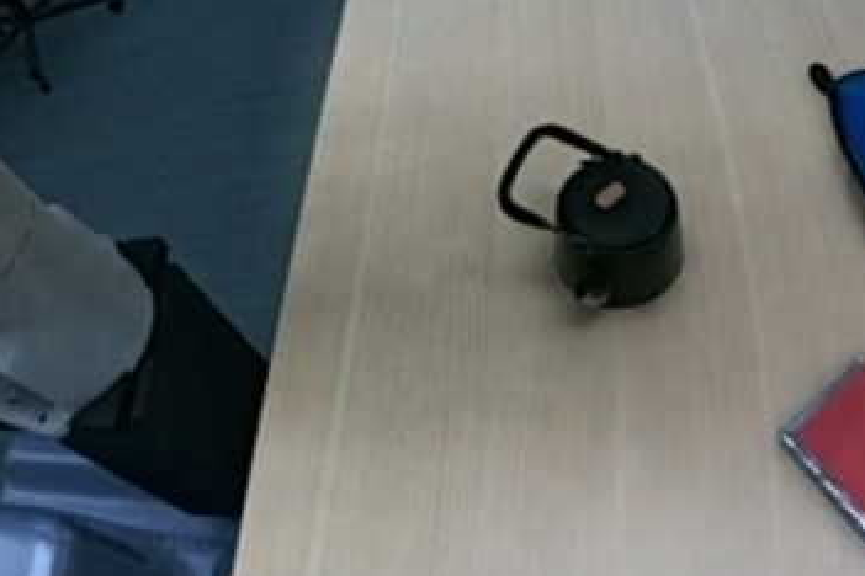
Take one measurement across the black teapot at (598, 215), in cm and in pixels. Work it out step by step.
Physical size ~ 13.8 cm
Edges: (522, 139), (671, 287)
Apparent size = sqrt((671 - 522)**2 + (287 - 139)**2) = 210 px
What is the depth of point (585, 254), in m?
0.450
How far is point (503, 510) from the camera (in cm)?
43.6
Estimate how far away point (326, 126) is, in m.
0.653
